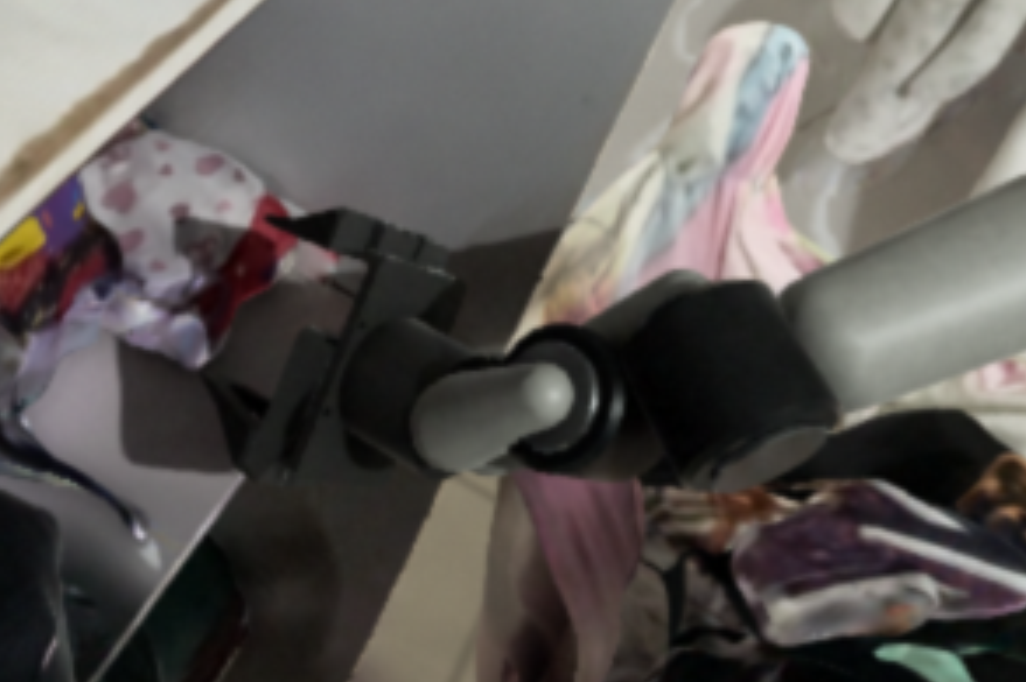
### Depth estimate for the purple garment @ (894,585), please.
about 0.930 metres

